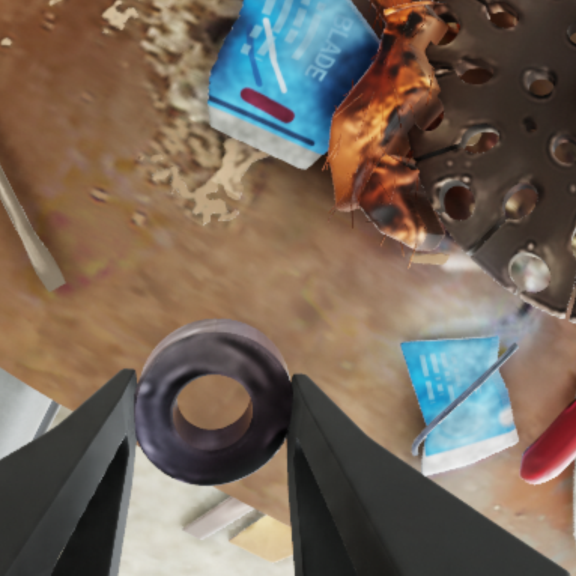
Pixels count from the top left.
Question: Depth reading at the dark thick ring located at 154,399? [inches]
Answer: 4.2 in

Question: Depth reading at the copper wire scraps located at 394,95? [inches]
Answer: 6.4 in

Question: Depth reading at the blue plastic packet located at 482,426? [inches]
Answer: 8.1 in

